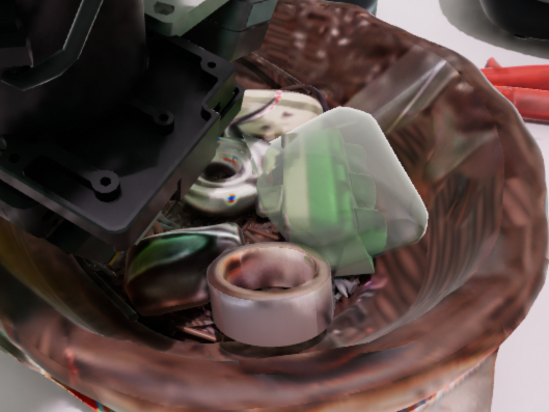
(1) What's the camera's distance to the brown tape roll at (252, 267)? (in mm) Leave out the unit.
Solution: 177
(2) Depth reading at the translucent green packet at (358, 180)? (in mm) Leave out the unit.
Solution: 174
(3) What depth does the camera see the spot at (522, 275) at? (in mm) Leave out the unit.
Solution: 123
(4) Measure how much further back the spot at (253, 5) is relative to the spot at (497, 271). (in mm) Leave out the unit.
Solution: 34
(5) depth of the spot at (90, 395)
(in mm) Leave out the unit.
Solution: 105
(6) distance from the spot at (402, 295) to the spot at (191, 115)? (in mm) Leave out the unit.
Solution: 104
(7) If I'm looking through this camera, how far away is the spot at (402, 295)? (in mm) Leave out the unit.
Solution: 174
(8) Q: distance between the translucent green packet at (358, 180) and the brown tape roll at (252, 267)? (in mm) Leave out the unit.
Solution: 51
